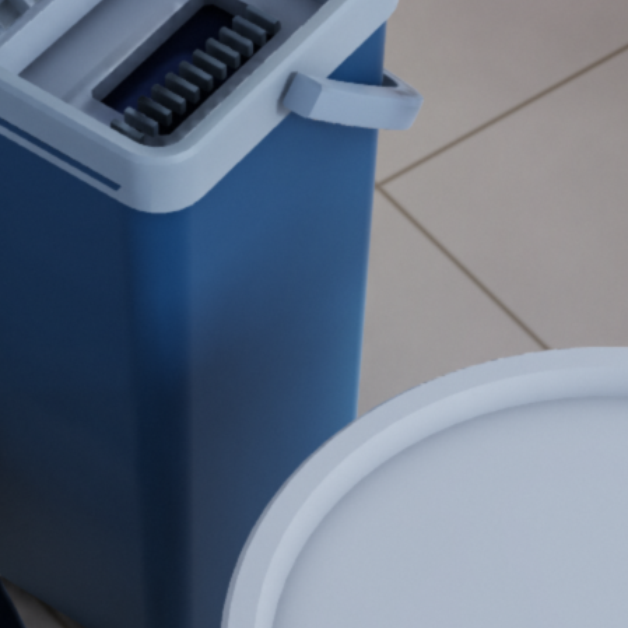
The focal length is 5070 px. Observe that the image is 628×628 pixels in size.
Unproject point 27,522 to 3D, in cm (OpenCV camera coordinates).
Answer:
(-13.7, 10.0, 242.6)

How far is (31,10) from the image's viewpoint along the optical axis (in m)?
2.23

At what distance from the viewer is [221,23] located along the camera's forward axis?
89.90 inches

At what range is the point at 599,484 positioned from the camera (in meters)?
2.13

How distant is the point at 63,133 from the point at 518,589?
28.1 cm

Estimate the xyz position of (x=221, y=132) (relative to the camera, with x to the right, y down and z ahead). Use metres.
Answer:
(-0.039, -0.078, 2.163)

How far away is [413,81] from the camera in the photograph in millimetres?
2709

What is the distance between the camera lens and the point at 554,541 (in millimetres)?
2111

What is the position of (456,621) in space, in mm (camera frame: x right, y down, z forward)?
(59, 127, 2083)

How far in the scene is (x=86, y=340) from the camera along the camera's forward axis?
7.457 ft

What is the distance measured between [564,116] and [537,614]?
2.131ft

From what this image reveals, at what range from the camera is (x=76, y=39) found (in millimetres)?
2257

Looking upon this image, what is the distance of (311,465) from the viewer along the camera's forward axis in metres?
2.12

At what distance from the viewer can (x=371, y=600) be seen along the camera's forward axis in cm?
209.0
